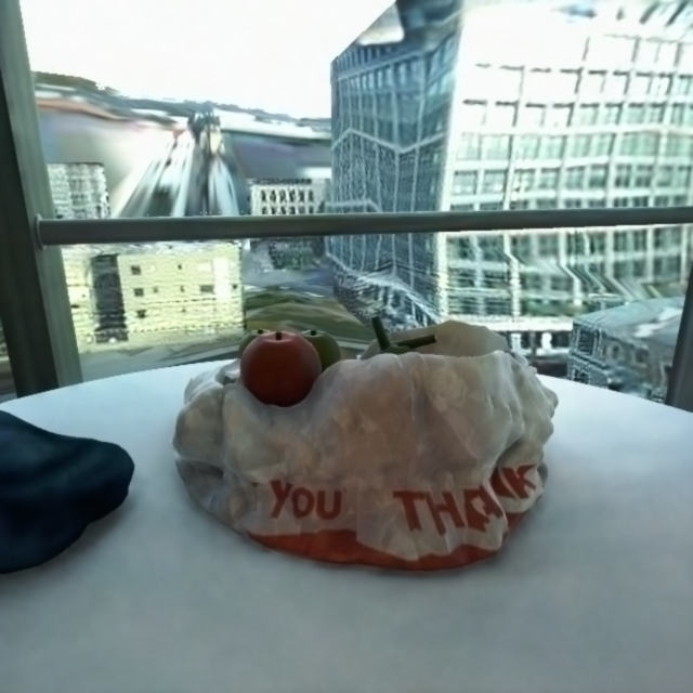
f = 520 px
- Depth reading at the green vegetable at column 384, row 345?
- 470 mm
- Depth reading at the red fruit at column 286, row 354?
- 402 mm
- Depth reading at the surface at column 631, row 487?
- 443 mm
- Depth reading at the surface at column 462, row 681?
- 272 mm
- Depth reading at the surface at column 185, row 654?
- 287 mm
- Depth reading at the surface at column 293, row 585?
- 336 mm
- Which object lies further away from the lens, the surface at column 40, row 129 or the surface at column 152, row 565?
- the surface at column 40, row 129
